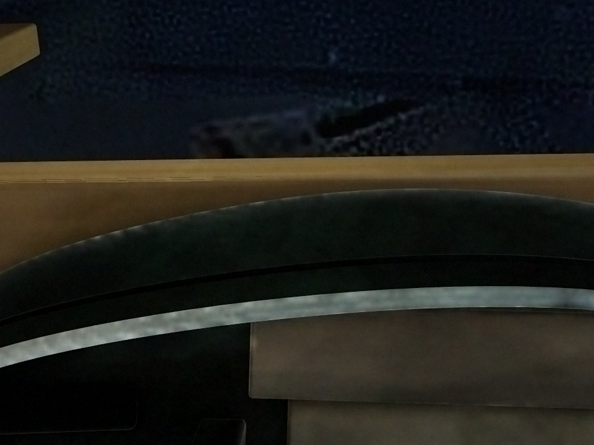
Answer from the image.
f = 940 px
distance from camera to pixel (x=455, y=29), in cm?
68.5
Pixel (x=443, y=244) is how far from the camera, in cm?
12.5
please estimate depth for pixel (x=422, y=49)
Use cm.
69.2
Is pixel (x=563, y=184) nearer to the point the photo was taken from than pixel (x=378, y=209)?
no
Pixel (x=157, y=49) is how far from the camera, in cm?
70.9
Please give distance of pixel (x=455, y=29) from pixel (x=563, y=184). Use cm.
53.9
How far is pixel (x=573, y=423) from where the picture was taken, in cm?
14.8
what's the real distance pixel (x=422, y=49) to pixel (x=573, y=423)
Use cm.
56.9
